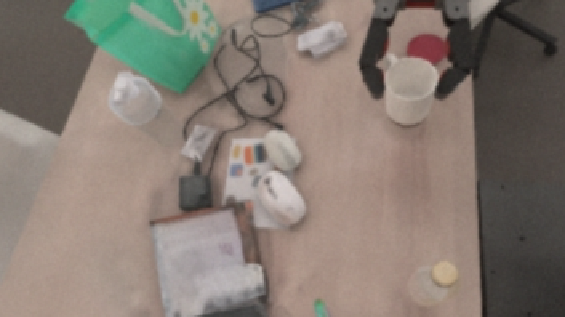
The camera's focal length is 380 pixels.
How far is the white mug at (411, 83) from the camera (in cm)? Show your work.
Physical size ~ 12.6 cm
Endpoints: (411, 57), (411, 127)
Size in pixels = 127 - 57 = 70 px
Depth = focal length * physical size / size in pixels = 380 * 12.6 / 70 = 68.4 cm
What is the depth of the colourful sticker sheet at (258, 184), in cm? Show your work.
Physical size ~ 18.7 cm
Endpoints: (255, 220), (262, 137)
Size in pixels = sqrt((262 - 255)**2 + (220 - 137)**2) = 83 px
Depth = focal length * physical size / size in pixels = 380 * 18.7 / 83 = 85.6 cm
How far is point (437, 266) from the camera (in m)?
0.48
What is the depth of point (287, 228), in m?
0.76
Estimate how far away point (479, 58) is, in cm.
159.8
